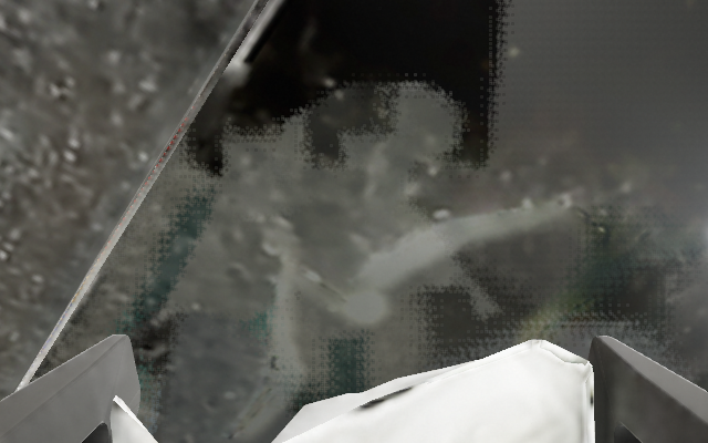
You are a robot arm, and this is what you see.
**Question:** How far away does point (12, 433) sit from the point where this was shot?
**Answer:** 7.6 centimeters.

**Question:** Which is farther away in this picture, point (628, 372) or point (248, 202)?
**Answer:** Point (248, 202).

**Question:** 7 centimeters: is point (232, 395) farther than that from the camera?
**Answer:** Yes.

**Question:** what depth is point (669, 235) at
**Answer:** 16.0 centimeters.

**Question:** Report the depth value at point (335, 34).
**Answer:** 13.4 centimeters.

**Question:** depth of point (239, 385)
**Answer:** 17.9 centimeters.

